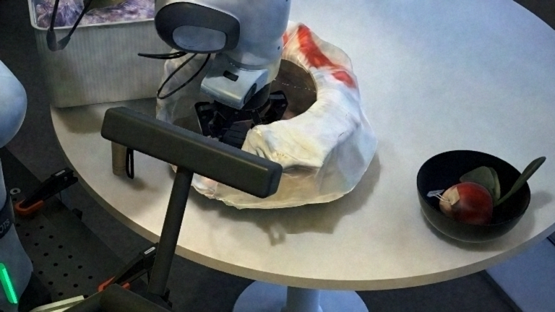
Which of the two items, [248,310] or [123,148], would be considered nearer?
[123,148]

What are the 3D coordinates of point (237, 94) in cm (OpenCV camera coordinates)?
(-5.4, -8.2, 128.1)

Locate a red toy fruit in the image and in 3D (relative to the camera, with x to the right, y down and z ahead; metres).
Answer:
[471,208], at (0.287, 0.078, 1.405)

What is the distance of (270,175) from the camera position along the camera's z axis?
82.4 cm

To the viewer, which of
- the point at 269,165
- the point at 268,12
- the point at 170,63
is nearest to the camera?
the point at 269,165

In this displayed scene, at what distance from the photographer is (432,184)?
1.49m

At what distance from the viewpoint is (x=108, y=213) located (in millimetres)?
2511

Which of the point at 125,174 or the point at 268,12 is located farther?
the point at 125,174

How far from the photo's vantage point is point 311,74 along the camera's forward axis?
144.9cm

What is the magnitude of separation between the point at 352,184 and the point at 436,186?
0.16 m

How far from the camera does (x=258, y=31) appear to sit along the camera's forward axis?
1.24 metres

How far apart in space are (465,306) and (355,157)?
1.04 m

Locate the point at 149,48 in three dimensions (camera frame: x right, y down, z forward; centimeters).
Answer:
(-21.4, -18.0, 159.5)

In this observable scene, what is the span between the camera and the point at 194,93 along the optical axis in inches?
59.89

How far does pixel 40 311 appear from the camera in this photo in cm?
124.2

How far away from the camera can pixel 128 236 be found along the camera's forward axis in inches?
96.44

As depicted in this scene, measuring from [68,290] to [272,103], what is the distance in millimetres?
403

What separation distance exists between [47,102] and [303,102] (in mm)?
1448

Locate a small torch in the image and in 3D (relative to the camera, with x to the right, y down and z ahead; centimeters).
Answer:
(123,164), at (-24.3, 1.3, 149.6)
